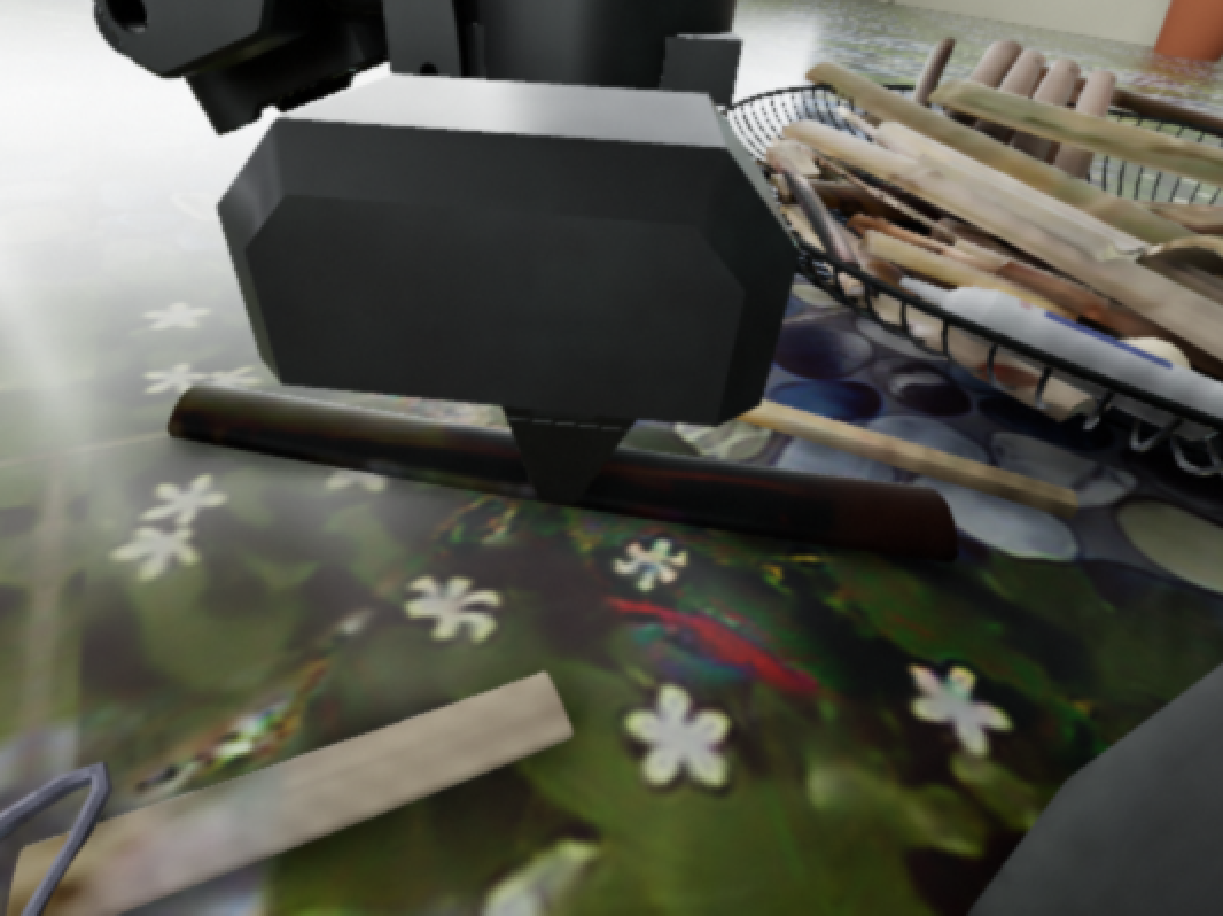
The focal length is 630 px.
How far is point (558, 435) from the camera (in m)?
0.146
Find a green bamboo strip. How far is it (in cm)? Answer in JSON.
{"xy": [1081, 129], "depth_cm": 36.6}
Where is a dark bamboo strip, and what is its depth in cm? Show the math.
Position in the image: (661, 480)
Endpoints: (172, 414), (954, 527)
Apparent size = √((954 − 172)² + (527 − 414)²) = 790 px
Actual size ≈ 23.4 cm
Distance = focal length × actual size ÷ apparent size = 630 × 23.4 ÷ 790 = 18.7 cm
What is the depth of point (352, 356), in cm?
7.1
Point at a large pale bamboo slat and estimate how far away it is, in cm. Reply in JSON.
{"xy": [1155, 295], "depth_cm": 23.7}
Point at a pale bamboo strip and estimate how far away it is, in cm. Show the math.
Position in the image: (281, 823)
Endpoints: (285, 762), (314, 840)
Apparent size = √((314 − 285)² + (840 − 762)²) = 83 px
Actual size ≈ 1.5 cm
Distance = focal length × actual size ÷ apparent size = 630 × 1.5 ÷ 83 = 11.4 cm
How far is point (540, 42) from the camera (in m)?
0.106
